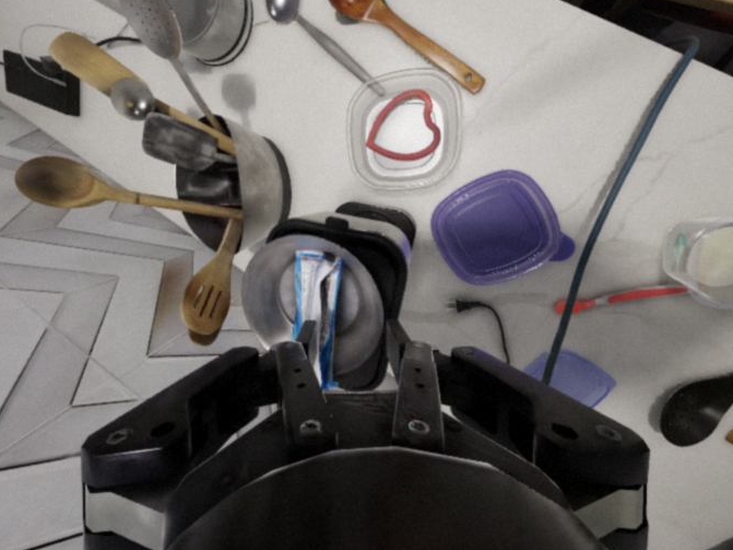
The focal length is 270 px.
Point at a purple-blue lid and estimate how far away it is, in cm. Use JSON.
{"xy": [479, 256], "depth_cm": 44.2}
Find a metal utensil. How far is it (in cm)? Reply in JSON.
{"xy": [282, 10], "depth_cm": 44.6}
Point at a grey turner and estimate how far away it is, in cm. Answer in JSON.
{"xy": [175, 150], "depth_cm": 37.8}
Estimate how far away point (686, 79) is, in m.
0.330
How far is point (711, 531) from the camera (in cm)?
43.7
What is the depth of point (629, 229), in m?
0.379
